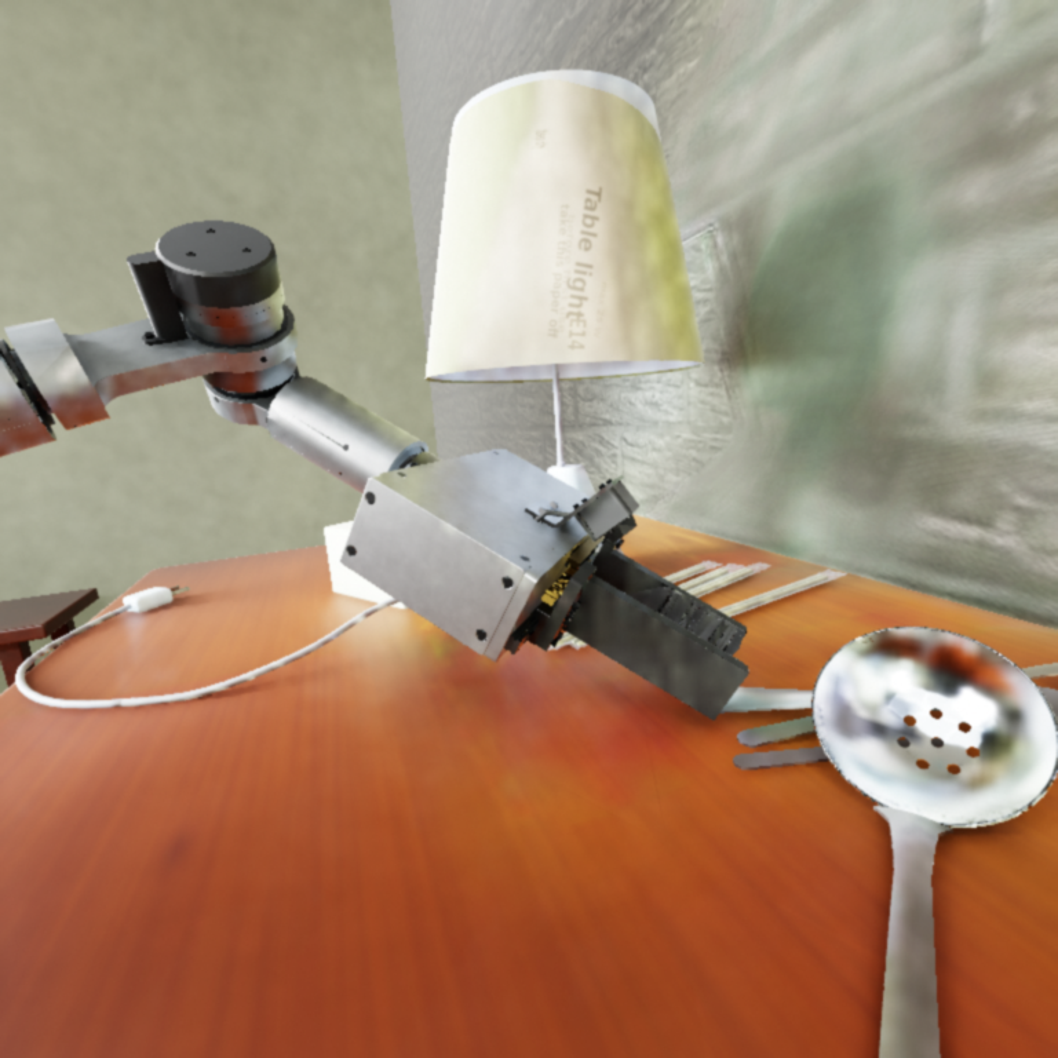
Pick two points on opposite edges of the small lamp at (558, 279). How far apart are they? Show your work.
Actual size ≈ 17.3 cm
Edges: (436, 267), (691, 294)
Size in pixels = sqrt((691 - 436)^2 + (294 - 267)^2) = 256 px
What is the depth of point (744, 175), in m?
0.523
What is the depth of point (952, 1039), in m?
0.124
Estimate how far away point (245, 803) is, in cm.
22.1
